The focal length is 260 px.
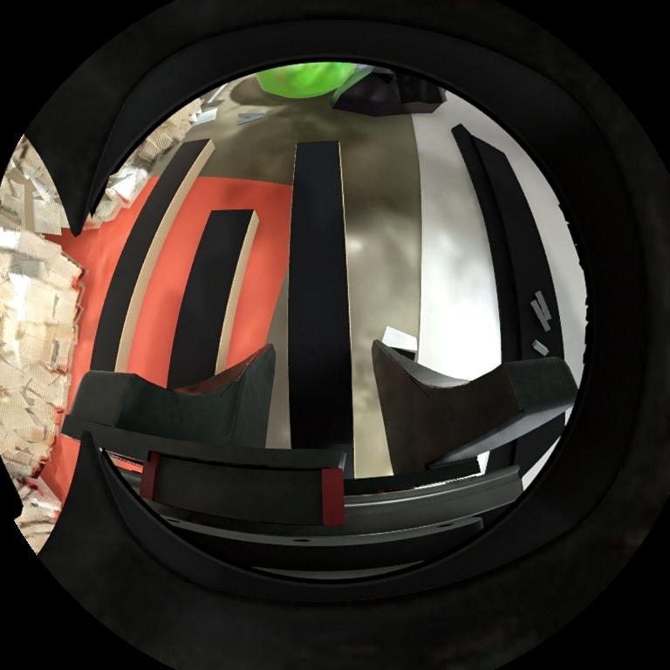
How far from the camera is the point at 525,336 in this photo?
160 millimetres

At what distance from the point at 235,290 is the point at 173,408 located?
5.24 inches

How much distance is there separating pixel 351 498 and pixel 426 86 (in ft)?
1.13

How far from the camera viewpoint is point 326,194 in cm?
17.5

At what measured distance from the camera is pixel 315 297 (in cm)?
16.1

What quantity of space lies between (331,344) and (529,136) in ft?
0.49

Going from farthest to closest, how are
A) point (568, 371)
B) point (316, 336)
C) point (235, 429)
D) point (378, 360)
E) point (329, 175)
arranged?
point (329, 175) → point (316, 336) → point (378, 360) → point (235, 429) → point (568, 371)

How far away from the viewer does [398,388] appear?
0.336 ft

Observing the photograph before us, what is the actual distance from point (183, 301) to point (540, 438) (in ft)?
0.97

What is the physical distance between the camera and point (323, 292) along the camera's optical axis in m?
0.16

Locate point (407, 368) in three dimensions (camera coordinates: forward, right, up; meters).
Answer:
(0.096, 0.028, -0.013)

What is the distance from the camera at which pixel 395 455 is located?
0.11 meters

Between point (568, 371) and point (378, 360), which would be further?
point (378, 360)

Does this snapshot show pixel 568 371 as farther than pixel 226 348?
No

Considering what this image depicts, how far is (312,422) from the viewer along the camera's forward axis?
0.15 metres

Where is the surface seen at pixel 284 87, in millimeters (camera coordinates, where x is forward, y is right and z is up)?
(193, -58, 286)

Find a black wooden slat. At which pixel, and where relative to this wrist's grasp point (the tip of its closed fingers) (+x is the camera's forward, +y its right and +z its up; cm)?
(324, 396), offset (0.4, 0.1, -3.5)

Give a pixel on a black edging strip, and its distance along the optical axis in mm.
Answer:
[511, 225], 177 mm

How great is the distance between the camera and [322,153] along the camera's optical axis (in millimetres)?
184
